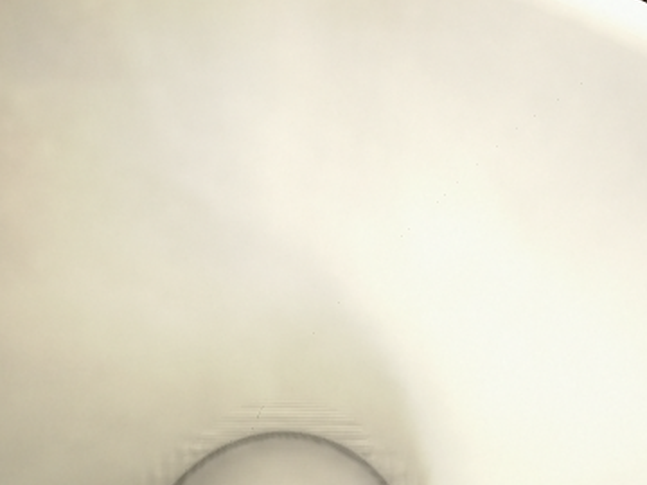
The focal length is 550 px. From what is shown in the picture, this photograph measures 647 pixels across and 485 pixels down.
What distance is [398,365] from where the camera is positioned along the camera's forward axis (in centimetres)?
8.1

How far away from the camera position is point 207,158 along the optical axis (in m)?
0.052

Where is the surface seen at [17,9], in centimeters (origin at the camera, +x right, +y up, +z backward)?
(-1.9, 1.5, -3.7)

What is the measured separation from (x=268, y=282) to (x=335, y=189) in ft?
0.065

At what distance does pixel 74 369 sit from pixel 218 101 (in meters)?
0.040

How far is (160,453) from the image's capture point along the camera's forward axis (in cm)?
10.1

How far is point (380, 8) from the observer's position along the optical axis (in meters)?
0.040

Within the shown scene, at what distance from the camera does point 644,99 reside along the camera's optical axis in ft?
0.122

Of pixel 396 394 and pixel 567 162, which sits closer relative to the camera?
pixel 567 162

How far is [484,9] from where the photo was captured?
38 mm

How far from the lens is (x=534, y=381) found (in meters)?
0.062

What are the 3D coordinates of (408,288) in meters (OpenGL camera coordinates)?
(0.010, -0.006, -0.066)

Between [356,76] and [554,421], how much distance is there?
45mm

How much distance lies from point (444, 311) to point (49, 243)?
0.043 m

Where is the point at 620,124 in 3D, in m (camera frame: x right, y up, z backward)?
(0.021, 0.008, -0.039)

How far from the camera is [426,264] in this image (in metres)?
0.061

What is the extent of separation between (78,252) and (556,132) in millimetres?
45

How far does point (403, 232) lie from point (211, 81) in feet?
0.081

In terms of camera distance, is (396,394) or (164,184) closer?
(164,184)

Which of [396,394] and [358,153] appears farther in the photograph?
[396,394]

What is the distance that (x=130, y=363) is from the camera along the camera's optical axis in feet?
0.245
